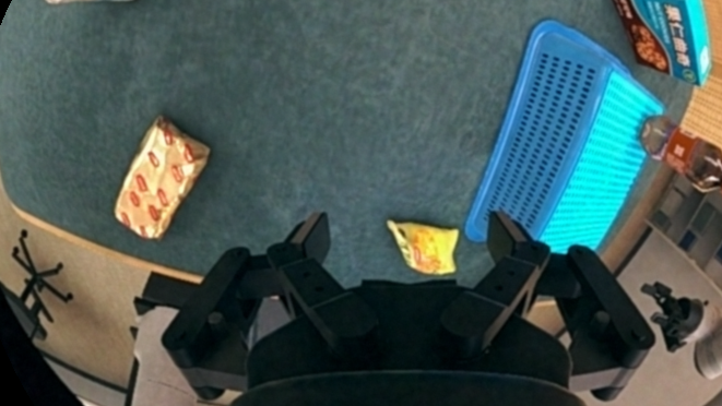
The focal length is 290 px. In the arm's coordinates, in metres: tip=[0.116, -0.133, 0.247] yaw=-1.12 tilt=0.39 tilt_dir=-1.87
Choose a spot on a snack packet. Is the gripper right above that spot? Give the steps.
Snack packet: at (418, 253)
Spot straight below the gripper: (358, 118)
Error right in the picture ≈ 0.054 m
Error up in the picture ≈ -0.171 m
Picture right, in the arm's axes = (cos(yaw), sin(yaw)) = (cos(-1.12), sin(-1.12)) = (0.436, -0.900)
Picture up, in the arm's axes = (-sin(yaw), cos(yaw)) = (0.900, 0.436)
Move = error right * picture right + error up * picture up = 0.054 * (0.436, -0.900) + (-0.171) * (0.900, 0.436) = (-0.130, -0.123) m
Goal = tip + move = (0.116, -0.133) + (-0.130, -0.123) = (-0.014, -0.256) m
Length of the move = sqrt((-0.130)^2 + (-0.123)^2) = 0.179 m
Lined up (within 0.02 m)? 0.179 >= 0.02, so no
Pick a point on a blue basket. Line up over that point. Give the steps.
Blue basket: at (586, 217)
Spot straight below the gripper: (358, 118)
Error right in the picture ≈ 0.292 m
Error up in the picture ≈ -0.134 m
Picture right, in the arm's axes = (cos(yaw), sin(yaw)) = (cos(-1.12), sin(-1.12)) = (0.436, -0.900)
Picture up, in the arm's axes = (-sin(yaw), cos(yaw)) = (0.900, 0.436)
Move = error right * picture right + error up * picture up = 0.292 * (0.436, -0.900) + (-0.134) * (0.900, 0.436) = (0.007, -0.321) m
Goal = tip + move = (0.116, -0.133) + (0.007, -0.321) = (0.123, -0.454) m
Length of the move = sqrt(0.007^2 + (-0.321)^2) = 0.321 m
Lined up before moving (within 0.02 m)? 0.321 >= 0.02, so no
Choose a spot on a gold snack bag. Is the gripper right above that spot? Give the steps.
Gold snack bag: at (152, 210)
Spot straight below the gripper: (358, 118)
Error right in the picture ≈ -0.260 m
Error up in the picture ≈ -0.051 m
Picture right, in the arm's axes = (cos(yaw), sin(yaw)) = (cos(-1.12), sin(-1.12)) = (0.436, -0.900)
Picture up, in the arm's axes = (-sin(yaw), cos(yaw)) = (0.900, 0.436)
Move = error right * picture right + error up * picture up = -0.260 * (0.436, -0.900) + (-0.051) * (0.900, 0.436) = (-0.159, 0.212) m
Goal = tip + move = (0.116, -0.133) + (-0.159, 0.212) = (-0.043, 0.079) m
Length of the move = sqrt((-0.159)^2 + 0.212^2) = 0.265 m
Lined up (within 0.02 m)? 0.265 >= 0.02, so no
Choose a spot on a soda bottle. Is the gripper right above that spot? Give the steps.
Soda bottle: at (661, 139)
Spot straight below the gripper: (358, 118)
Error right in the picture ≈ 0.349 m
Error up in the picture ≈ 0.004 m
Picture right, in the arm's axes = (cos(yaw), sin(yaw)) = (cos(-1.12), sin(-1.12)) = (0.436, -0.900)
Picture up, in the arm's axes = (-sin(yaw), cos(yaw)) = (0.900, 0.436)
Move = error right * picture right + error up * picture up = 0.349 * (0.436, -0.900) + 0.004 * (0.900, 0.436) = (0.156, -0.312) m
Goal = tip + move = (0.116, -0.133) + (0.156, -0.312) = (0.272, -0.445) m
Length of the move = sqrt(0.156^2 + (-0.312)^2) = 0.349 m
Lined up (within 0.02 m)? 0.349 >= 0.02, so no
